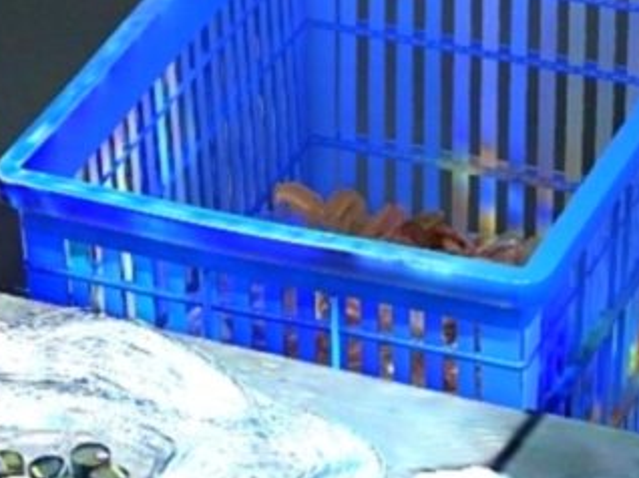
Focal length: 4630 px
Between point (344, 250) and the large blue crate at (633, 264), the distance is 0.4 metres.
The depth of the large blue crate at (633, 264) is 4.2 metres.
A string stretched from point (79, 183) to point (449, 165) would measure 0.7 metres.
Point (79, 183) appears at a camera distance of 4.0 metres.
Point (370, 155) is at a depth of 4.7 metres.
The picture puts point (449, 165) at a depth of 4.6 metres.
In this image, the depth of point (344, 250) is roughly 3.9 metres.
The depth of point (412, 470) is 3.8 metres.
